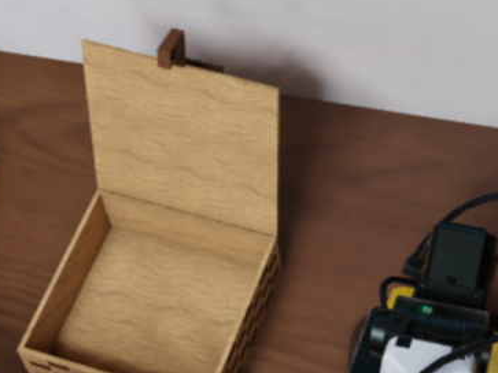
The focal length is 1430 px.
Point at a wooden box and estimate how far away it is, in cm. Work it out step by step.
Location: (117, 310)
Edge pixels: (83, 217), (279, 258)
Apparent span = √((279 - 83)² + (258 - 217)²) = 200 px
Real span ≈ 20.3 cm
Depth = focal length · real span / apparent span = 1430 · 20.3 / 200 = 145.1 cm
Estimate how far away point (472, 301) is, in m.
1.07
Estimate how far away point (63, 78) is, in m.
1.61
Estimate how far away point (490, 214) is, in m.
1.50
